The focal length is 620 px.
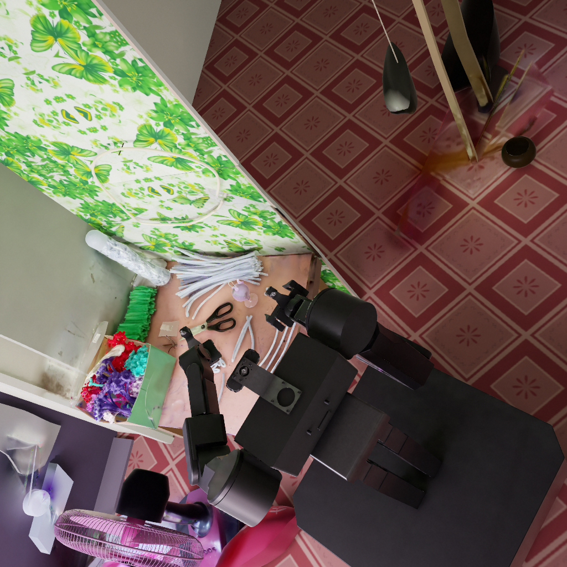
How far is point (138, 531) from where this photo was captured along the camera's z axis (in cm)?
181.6

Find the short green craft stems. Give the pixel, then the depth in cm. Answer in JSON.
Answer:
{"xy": [137, 329], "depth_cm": 211.0}

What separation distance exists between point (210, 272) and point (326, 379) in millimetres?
927

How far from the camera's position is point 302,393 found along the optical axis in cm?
123.0

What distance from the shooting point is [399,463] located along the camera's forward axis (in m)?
1.76

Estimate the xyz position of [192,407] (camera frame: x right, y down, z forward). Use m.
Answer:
(-0.243, 0.332, 1.655)

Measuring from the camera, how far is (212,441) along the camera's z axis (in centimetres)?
159.9

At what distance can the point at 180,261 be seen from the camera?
6.977 ft

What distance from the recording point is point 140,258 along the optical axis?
2.14 metres

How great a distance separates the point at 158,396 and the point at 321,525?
63.4 centimetres

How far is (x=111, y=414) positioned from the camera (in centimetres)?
183.3

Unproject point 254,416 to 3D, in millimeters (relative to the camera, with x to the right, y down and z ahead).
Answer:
(-59, 271, 1256)

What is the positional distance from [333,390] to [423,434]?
0.62 meters

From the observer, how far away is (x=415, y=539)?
1.66 m

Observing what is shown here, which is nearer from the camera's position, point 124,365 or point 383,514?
point 383,514

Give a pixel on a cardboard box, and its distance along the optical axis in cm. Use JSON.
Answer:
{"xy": [144, 412], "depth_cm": 190.0}

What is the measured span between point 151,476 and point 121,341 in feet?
1.43

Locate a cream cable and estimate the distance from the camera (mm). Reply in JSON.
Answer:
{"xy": [143, 148], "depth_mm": 1522}

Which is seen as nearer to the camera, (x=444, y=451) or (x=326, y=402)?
(x=326, y=402)

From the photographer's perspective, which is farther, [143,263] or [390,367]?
[143,263]
